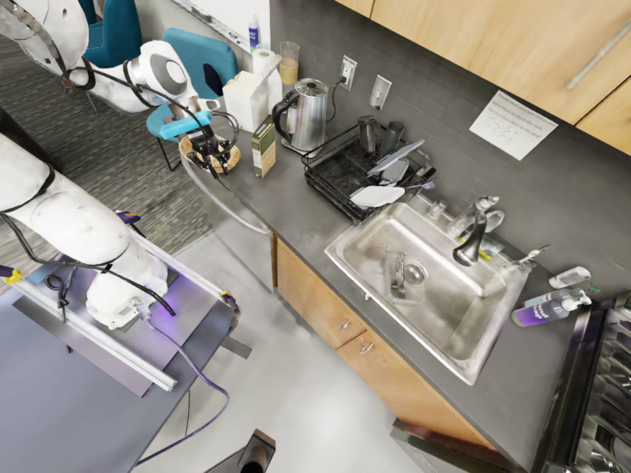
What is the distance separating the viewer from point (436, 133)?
0.89 metres

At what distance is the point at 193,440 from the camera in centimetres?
119.7

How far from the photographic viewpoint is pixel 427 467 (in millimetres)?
1075

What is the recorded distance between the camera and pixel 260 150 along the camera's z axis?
0.83 m

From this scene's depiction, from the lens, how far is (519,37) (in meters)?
0.42

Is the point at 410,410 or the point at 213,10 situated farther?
the point at 213,10

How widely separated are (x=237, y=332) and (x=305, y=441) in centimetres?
64.8

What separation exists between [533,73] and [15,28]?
30.78 inches

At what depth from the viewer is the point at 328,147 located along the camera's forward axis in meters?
1.08

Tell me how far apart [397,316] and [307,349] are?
2.910 feet

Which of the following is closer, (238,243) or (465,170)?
(465,170)

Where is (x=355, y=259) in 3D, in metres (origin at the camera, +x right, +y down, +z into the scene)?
(0.155, 0.089, 0.960)

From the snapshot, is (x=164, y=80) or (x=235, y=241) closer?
(x=164, y=80)

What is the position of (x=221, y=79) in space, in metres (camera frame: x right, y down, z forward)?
(-0.621, -1.037, 1.657)

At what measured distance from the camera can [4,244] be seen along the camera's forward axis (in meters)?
1.55

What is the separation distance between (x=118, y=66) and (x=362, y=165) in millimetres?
795

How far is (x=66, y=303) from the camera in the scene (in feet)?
2.25
